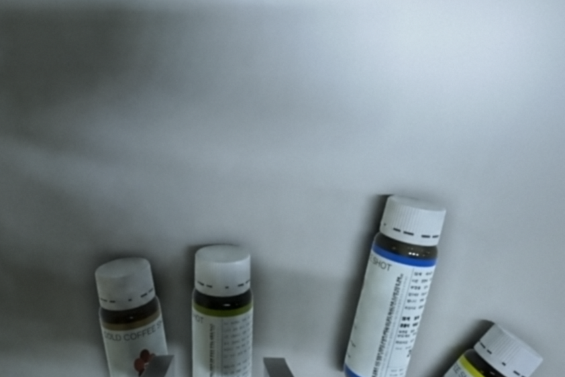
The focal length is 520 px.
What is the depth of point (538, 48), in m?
0.19
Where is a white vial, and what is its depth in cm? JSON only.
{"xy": [387, 272], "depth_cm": 19.4}
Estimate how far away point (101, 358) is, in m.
0.23
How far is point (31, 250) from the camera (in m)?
0.21
